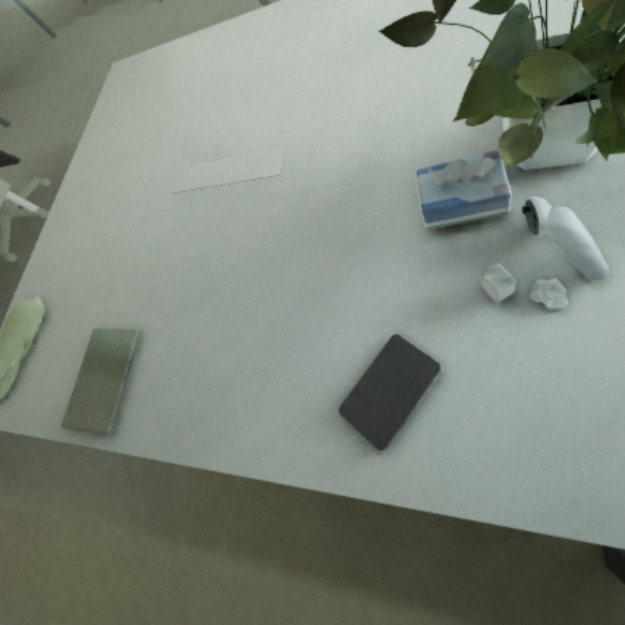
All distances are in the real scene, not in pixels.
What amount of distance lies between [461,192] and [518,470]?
36.8cm

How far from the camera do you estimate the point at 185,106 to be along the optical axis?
99.3cm

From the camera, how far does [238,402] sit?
26.21 inches

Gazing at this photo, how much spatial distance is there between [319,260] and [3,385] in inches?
30.18

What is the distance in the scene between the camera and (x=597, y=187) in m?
0.548

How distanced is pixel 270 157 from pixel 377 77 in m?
0.281

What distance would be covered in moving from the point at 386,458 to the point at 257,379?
23.6cm

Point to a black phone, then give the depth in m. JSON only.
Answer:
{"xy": [380, 402], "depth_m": 0.566}

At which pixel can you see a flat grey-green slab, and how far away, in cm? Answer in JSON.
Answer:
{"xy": [107, 370], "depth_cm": 78.1}

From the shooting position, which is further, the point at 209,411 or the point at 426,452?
the point at 209,411

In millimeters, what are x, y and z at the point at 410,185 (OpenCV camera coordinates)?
(170, -226, 663)

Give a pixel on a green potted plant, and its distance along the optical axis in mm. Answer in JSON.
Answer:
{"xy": [558, 84], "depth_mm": 346}

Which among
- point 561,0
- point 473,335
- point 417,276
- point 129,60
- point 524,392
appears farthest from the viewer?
point 129,60

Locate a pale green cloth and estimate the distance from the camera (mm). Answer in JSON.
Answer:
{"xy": [19, 335], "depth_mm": 902}

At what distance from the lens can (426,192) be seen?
581 mm

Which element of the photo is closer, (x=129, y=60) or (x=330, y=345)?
(x=330, y=345)

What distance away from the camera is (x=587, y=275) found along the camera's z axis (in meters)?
0.508

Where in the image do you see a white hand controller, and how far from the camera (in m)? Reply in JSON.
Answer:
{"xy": [555, 225], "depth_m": 0.508}

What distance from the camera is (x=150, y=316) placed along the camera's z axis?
0.801 m

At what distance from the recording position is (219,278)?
30.03 inches

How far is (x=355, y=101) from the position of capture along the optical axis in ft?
2.521

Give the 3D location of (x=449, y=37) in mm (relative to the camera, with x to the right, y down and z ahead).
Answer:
(276, -557, 727)
